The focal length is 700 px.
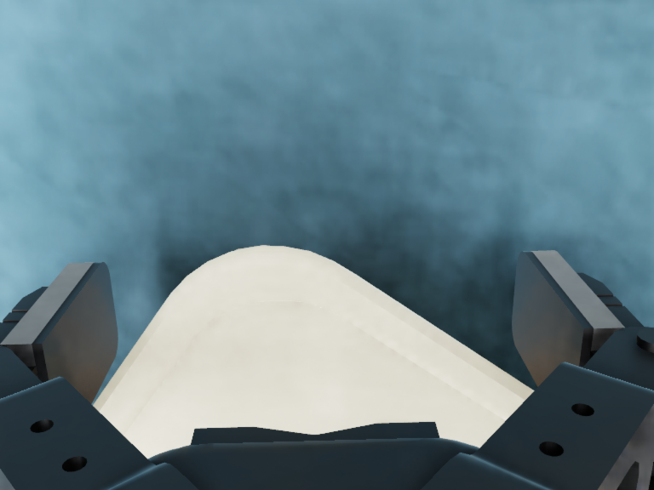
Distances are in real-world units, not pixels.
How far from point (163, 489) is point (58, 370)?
0.192 feet

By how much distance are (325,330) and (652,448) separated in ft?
0.188

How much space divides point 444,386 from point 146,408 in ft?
0.183

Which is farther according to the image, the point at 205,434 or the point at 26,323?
the point at 26,323

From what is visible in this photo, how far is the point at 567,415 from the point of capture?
79 millimetres

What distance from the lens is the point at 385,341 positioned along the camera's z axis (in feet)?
0.407

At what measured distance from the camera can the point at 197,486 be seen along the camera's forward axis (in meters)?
0.078

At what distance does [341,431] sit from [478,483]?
0.026 metres

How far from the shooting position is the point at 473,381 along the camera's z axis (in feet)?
0.414

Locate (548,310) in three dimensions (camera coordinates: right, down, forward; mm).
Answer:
(40, 12, 127)

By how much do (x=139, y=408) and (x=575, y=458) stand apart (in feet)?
0.273

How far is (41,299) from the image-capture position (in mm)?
124

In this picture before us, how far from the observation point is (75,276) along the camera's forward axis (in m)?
0.134

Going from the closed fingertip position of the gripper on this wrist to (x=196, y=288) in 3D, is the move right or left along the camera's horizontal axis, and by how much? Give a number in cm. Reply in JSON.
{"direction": "left", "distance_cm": 1.9}

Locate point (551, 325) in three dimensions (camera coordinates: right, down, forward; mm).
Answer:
(41, 15, 126)

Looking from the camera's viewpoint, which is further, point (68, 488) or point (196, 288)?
point (196, 288)

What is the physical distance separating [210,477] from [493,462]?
0.032 meters

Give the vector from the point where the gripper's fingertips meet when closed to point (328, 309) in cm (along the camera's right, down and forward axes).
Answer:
(0.3, 0.2, -3.2)

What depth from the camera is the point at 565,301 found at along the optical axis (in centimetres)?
12.0

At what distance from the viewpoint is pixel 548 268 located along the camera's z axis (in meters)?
0.134

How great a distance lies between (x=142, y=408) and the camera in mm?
130

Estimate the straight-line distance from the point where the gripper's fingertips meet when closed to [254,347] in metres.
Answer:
0.031

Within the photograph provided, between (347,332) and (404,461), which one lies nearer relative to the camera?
(404,461)

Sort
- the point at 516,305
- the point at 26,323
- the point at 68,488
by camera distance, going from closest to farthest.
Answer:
the point at 68,488 → the point at 26,323 → the point at 516,305

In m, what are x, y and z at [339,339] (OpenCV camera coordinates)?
(0.002, 0.017, 0.127)

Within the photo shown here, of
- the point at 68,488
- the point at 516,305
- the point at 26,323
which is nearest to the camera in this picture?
the point at 68,488
